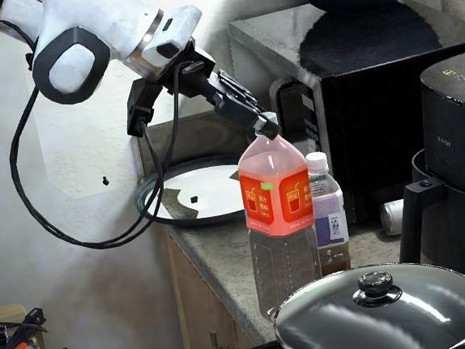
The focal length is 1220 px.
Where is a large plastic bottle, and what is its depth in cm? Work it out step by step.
Location: (287, 230)
Edge pixels: (248, 230), (314, 220)
Size in the image = √((314 - 248)² + (230 - 220)²) = 67 px
Real size ≈ 9.2 cm
Distance from the camera = focal length · real size / size in the image = 1220 · 9.2 / 67 = 167.5 cm
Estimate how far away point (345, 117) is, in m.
1.963
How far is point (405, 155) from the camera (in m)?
2.009
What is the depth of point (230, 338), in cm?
211.7
